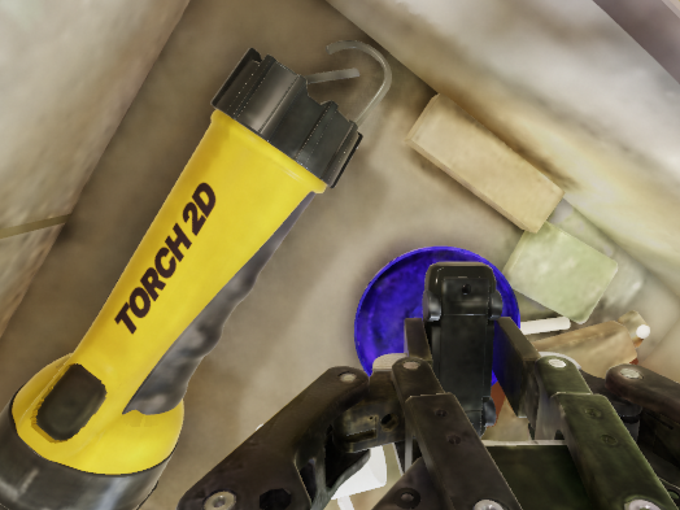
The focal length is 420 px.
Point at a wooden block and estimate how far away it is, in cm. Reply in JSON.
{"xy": [441, 136], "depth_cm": 18.5}
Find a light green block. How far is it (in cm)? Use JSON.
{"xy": [546, 258], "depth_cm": 21.5}
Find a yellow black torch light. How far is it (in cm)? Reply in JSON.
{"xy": [138, 347], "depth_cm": 14.8}
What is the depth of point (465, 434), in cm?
8.5
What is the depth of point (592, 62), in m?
0.12
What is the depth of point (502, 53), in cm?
14.2
